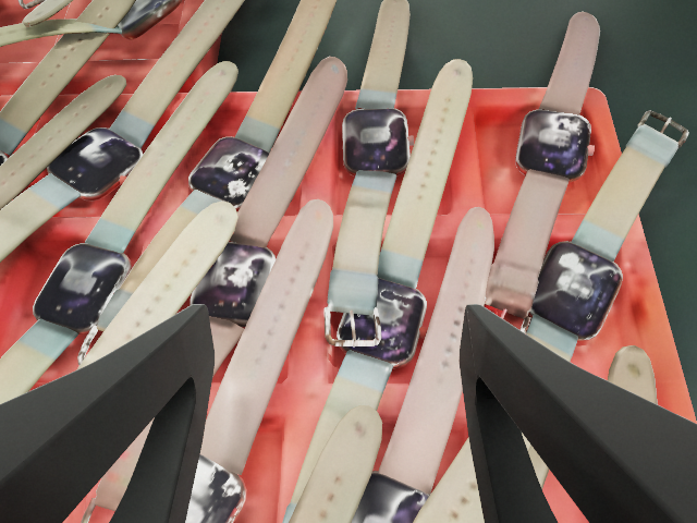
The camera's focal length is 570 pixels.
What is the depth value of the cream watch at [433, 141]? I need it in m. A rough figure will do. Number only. 0.29
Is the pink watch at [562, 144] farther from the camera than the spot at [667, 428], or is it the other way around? pink watch at [562, 144]
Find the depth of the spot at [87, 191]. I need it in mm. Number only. 288
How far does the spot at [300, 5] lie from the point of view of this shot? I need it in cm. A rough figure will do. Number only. 33
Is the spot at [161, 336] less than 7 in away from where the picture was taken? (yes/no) yes
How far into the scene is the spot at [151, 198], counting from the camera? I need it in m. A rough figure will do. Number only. 0.28
